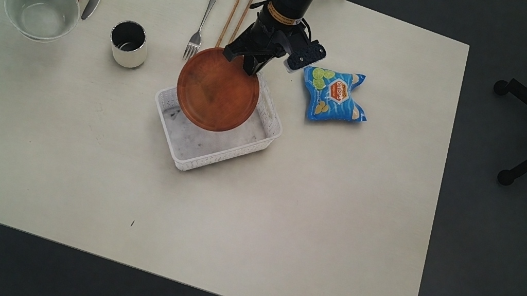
Query: Can you tell whether the shiny silver metal cup @ column 125, row 48 is broader than 15 centimeters? (Y/N)
Result: N.
Query: Need the farther of the reddish brown tableware @ column 211, row 77 and the metal fork @ column 194, row 40 from the camera.
Result: The metal fork.
Query: Sanity check: how long is the shiny silver metal cup @ column 125, row 48 really in cm?
Result: 9 centimeters.
